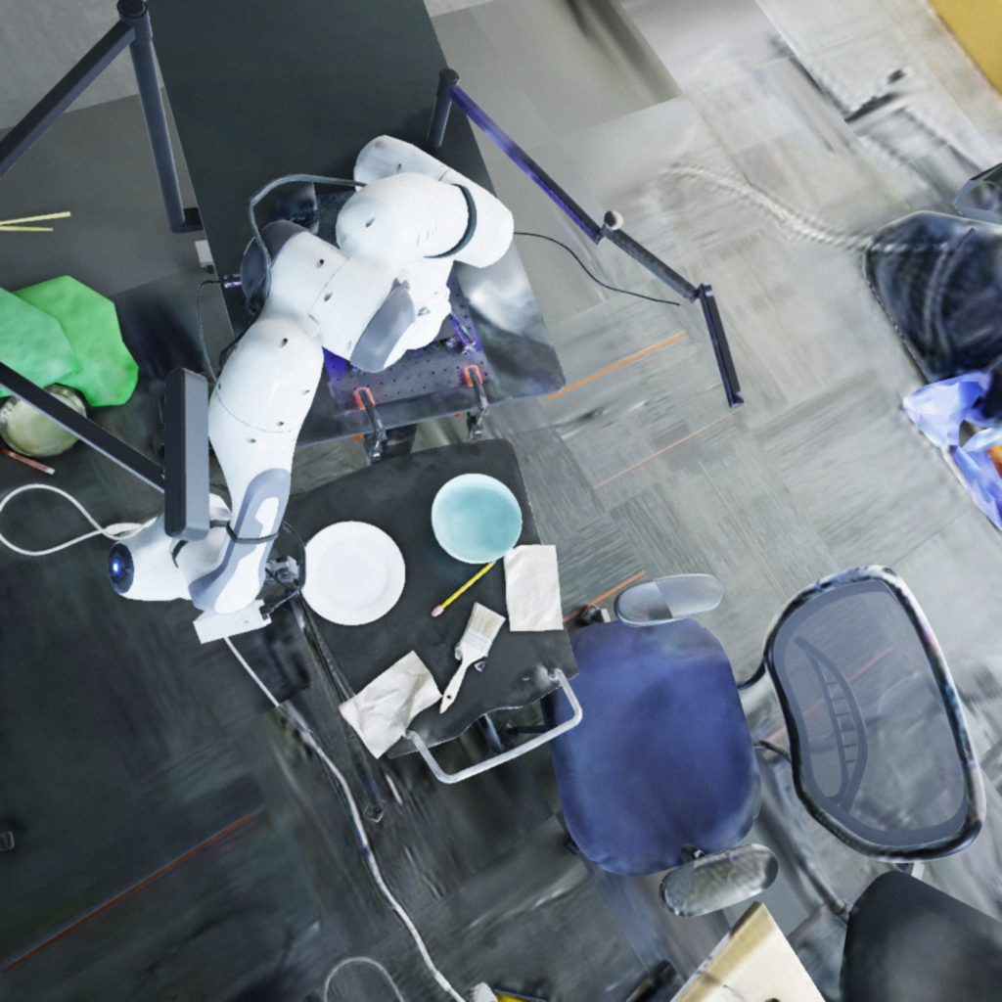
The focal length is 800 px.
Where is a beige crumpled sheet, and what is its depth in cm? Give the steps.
Pixel: (376, 707)
Endpoints: (357, 732), (432, 676)
Size in the image = √((432 - 357)² + (732 - 676)²) = 94 px
Physical size ≈ 15.7 cm
Depth = focal length · physical size / size in the image = 800 · 15.7 / 94 = 133.6 cm
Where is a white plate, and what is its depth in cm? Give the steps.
Pixel: (361, 583)
Endpoints: (349, 625), (358, 521)
Size in the image = √((358 - 349)² + (625 - 521)²) = 104 px
Physical size ≈ 19.0 cm
Depth = focal length · physical size / size in the image = 800 · 19.0 / 104 = 146.2 cm
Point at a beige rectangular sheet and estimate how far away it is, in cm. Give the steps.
Pixel: (537, 591)
Endpoints: (528, 545), (536, 630)
Size in the image = √((536 - 528)² + (630 - 545)²) = 85 px
Physical size ≈ 16.5 cm
Depth = focal length · physical size / size in the image = 800 · 16.5 / 85 = 155.3 cm
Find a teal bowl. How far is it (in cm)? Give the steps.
Pixel: (464, 505)
Endpoints: (431, 518), (521, 518)
Size in the image = 521 - 431 = 90 px
Physical size ≈ 16.8 cm
Depth = focal length · physical size / size in the image = 800 · 16.8 / 90 = 149.3 cm
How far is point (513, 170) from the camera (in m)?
2.707
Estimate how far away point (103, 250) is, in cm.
226.4
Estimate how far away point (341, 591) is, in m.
1.434
